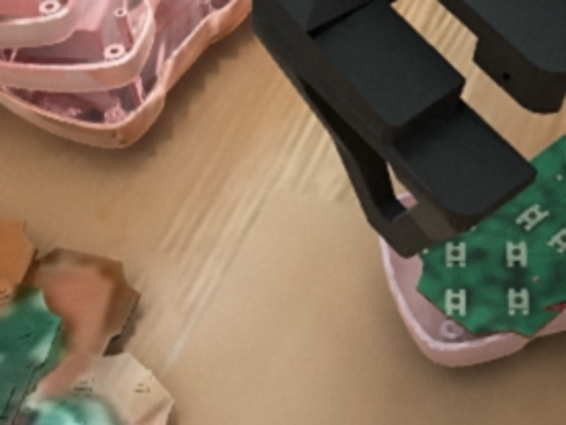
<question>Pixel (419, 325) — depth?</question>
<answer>Around 357 mm.</answer>
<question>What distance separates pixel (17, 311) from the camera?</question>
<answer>Maybe 380 mm.</answer>
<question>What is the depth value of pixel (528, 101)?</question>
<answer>The camera is 268 mm from pixel (528, 101).</answer>
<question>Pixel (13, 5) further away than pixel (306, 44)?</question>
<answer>yes</answer>
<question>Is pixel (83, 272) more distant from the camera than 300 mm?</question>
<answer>yes</answer>
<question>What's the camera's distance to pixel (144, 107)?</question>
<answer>Roughly 419 mm.</answer>
